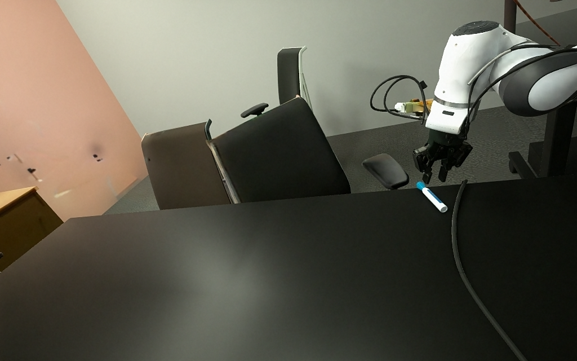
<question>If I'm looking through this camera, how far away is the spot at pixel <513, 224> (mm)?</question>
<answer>643 mm</answer>
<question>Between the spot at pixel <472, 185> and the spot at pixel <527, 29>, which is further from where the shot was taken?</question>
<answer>the spot at pixel <527, 29></answer>
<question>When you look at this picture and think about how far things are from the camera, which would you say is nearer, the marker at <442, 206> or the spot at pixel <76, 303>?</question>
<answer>the marker at <442, 206></answer>
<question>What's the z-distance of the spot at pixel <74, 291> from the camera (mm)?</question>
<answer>936 mm</answer>
